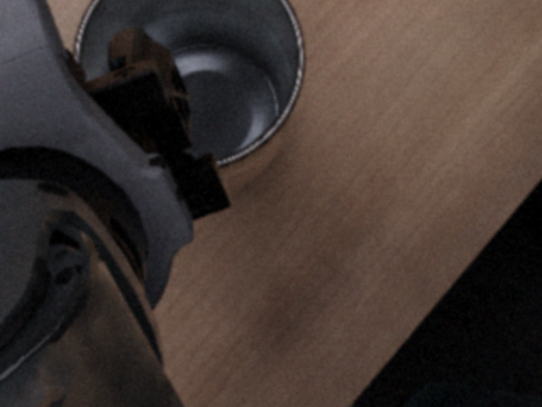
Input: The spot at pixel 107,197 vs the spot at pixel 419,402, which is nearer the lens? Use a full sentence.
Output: In this photo, of the spot at pixel 107,197 and the spot at pixel 419,402, the one closer to the camera is the spot at pixel 107,197.
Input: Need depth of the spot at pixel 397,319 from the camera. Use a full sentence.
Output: Judging by eye, the spot at pixel 397,319 is 440 millimetres from the camera.
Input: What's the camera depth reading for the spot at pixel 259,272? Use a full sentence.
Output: In this image, the depth of the spot at pixel 259,272 is roughly 443 millimetres.
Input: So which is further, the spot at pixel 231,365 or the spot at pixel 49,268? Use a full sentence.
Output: Comparing how far the spot at pixel 231,365 and the spot at pixel 49,268 are from the camera, the farther is the spot at pixel 231,365.
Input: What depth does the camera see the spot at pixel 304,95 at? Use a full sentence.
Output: In camera coordinates, the spot at pixel 304,95 has a depth of 454 millimetres.
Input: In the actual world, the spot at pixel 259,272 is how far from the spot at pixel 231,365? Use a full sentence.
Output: The segment joining the spot at pixel 259,272 and the spot at pixel 231,365 has a length of 38 millimetres.
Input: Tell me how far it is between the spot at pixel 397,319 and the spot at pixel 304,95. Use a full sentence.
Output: Taking depth into account, the spot at pixel 397,319 and the spot at pixel 304,95 are 97 millimetres apart.
